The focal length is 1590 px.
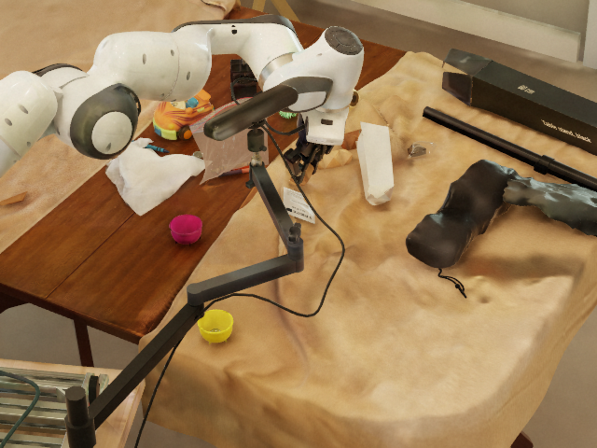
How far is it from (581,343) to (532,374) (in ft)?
3.584

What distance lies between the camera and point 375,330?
265.7 cm

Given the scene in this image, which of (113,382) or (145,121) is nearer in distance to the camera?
(113,382)

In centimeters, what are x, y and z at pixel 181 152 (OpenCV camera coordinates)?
(-22.8, -13.9, 309.4)

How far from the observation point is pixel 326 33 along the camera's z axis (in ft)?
8.758

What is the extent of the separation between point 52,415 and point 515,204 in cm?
89.6

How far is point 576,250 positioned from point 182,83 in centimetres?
79.0

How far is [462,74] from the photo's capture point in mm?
3151

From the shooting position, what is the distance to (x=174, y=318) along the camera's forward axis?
2.298 meters

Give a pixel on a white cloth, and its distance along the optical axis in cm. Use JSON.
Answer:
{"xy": [139, 170], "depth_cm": 300.3}

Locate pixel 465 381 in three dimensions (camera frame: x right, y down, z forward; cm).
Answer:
(26.9, 25.4, 257.1)

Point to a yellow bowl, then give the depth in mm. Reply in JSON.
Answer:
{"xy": [218, 321], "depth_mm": 2674}

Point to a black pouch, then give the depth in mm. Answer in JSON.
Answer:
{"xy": [440, 243], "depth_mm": 2766}

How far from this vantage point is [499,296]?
2728 millimetres

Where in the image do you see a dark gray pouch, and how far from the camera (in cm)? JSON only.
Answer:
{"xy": [562, 203], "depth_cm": 284.5}

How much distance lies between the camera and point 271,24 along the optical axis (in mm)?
2703

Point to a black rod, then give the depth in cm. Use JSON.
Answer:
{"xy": [457, 125], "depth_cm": 310.5}

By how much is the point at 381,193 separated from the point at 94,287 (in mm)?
543

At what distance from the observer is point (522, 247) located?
9.279 ft

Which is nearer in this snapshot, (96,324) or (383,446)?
(383,446)

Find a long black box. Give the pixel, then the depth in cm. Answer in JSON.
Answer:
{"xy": [485, 82], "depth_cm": 312.5}

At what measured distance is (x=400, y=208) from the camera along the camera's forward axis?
2918mm
